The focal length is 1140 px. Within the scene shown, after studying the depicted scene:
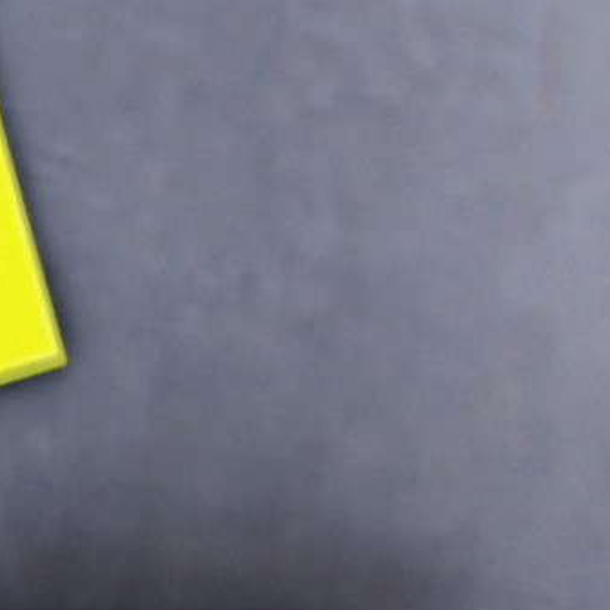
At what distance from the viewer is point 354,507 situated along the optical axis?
0.214m

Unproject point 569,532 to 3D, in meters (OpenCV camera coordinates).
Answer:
(0.048, 0.041, 0.216)

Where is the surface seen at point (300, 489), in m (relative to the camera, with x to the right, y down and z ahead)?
(-0.001, 0.034, 0.214)

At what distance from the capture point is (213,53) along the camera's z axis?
228mm

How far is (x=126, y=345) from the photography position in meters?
0.216

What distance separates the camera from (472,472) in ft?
0.711

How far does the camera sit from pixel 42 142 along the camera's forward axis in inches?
8.73

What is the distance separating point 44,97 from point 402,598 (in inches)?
4.63

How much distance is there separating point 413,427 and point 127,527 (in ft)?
0.183

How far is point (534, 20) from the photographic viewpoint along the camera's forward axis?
0.770 ft

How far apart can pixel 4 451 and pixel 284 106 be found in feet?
0.283

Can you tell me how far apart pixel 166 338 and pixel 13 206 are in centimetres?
3.8

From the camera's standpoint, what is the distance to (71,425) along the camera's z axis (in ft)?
0.696

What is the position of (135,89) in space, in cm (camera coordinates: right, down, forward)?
(-3.4, -4.3, 22.5)

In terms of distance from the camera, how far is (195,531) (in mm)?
211

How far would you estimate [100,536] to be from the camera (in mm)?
209
